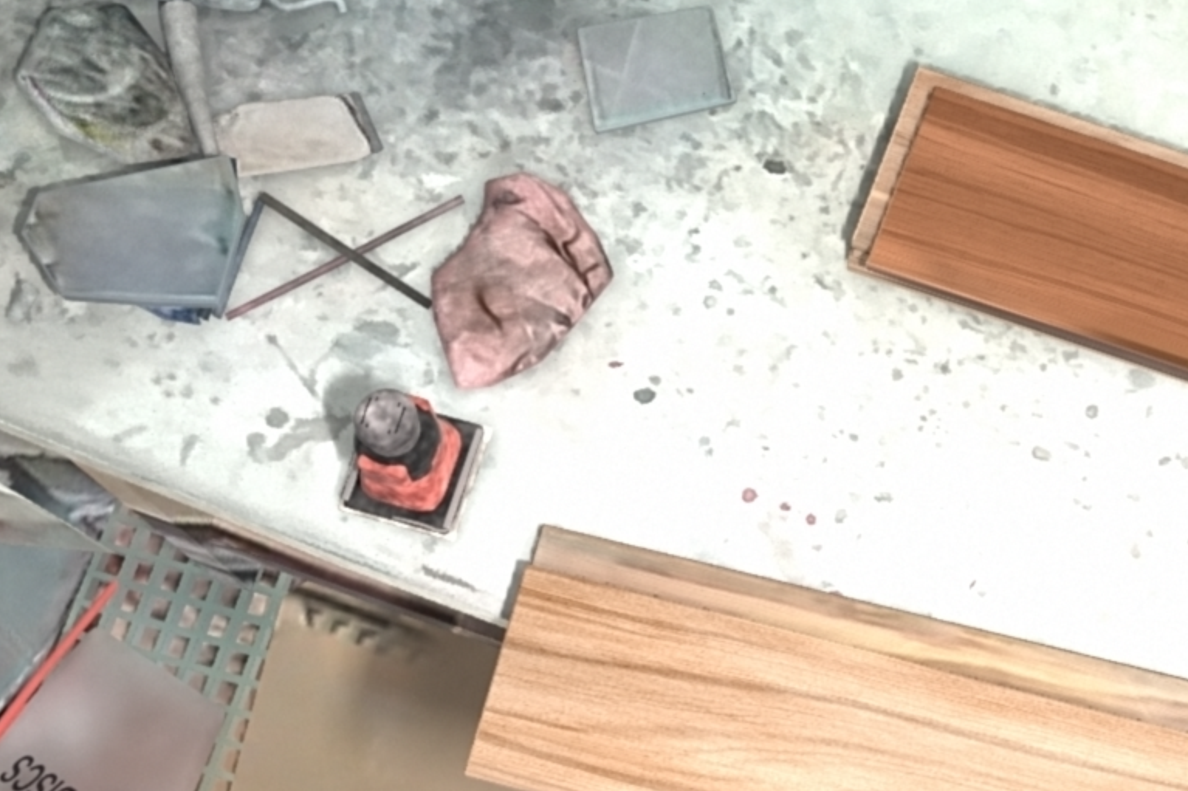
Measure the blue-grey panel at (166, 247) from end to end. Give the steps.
Real span ~ 16.9 cm
Edge pixels: (46, 272), (241, 233)
Span in the image = sqrt((241 - 46)**2 + (272 - 233)**2) = 199 px
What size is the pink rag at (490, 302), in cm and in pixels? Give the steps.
Real span ~ 18.1 cm
Edge pixels: (446, 357), (573, 202)
Span in the image = sqrt((573 - 446)**2 + (357 - 202)**2) = 200 px
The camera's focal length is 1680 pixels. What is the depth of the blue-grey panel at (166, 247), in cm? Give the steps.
Distance from the camera = focal length * real span / span in the image = 1680 * 16.9 / 199 = 142.7 cm
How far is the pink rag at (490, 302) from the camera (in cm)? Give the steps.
Distance from the camera = focal length * real span / span in the image = 1680 * 18.1 / 200 = 152.0 cm
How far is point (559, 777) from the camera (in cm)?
132.9
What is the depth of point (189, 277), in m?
1.431
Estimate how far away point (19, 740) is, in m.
2.078
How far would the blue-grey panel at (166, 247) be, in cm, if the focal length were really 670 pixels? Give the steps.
Distance from the camera = focal length * real span / span in the image = 670 * 16.9 / 199 = 56.9 cm
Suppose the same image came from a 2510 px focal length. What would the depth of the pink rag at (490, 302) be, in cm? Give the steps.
Distance from the camera = focal length * real span / span in the image = 2510 * 18.1 / 200 = 227.2 cm
